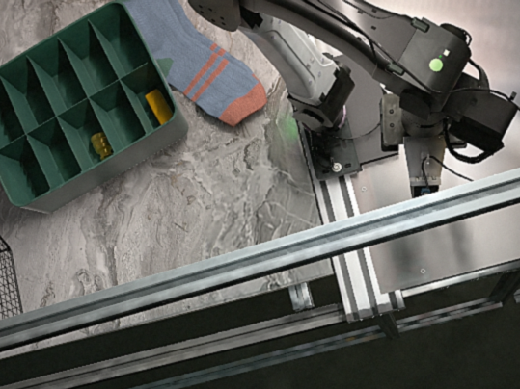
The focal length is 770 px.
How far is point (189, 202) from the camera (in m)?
1.236
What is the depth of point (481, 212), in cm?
78.1
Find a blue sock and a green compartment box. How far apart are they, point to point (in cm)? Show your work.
Blue sock: pixel (177, 5), depth: about 128.8 cm
Green compartment box: pixel (64, 75), depth: about 130.2 cm
Gap in the image plane: about 22.5 cm
Depth gap = 130.2 - 128.8 = 1.4 cm
Distance = sqrt(gap in the image plane^2 + depth gap^2) = sqrt(22.5^2 + 1.4^2) = 22.5 cm
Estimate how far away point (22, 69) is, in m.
1.256
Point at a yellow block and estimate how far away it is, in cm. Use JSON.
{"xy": [166, 112], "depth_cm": 123.5}
